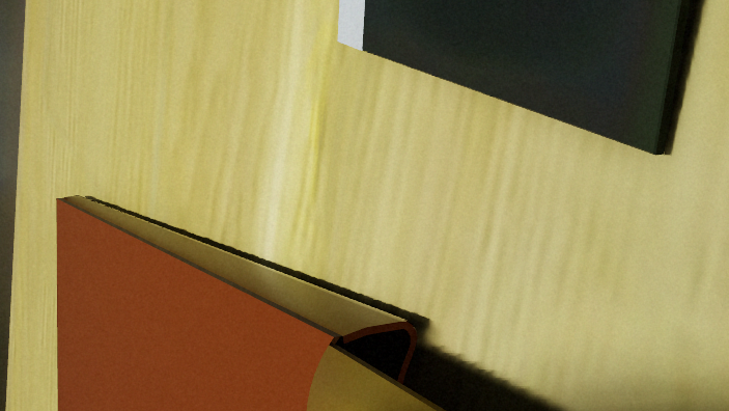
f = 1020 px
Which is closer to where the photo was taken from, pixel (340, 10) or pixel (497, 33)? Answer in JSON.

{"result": "pixel (497, 33)"}

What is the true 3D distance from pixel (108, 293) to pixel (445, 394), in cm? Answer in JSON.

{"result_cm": 15.5}

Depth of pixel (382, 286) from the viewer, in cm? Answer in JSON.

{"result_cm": 22.2}

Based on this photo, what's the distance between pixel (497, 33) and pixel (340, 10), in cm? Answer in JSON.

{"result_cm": 5.5}

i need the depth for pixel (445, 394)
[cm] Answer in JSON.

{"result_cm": 20.5}

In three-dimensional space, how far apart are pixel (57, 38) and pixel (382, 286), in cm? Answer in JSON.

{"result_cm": 23.5}

